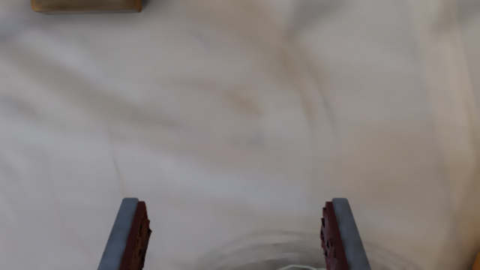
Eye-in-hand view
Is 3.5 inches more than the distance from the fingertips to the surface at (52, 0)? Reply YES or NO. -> NO
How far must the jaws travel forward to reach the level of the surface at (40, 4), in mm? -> About 91 millimeters
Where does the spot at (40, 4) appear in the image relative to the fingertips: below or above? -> Above
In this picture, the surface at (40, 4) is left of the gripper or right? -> Left
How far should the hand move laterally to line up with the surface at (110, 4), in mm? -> Left by 59 millimeters
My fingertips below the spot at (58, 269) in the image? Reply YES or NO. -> NO
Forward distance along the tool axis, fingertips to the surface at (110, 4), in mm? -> About 91 millimeters
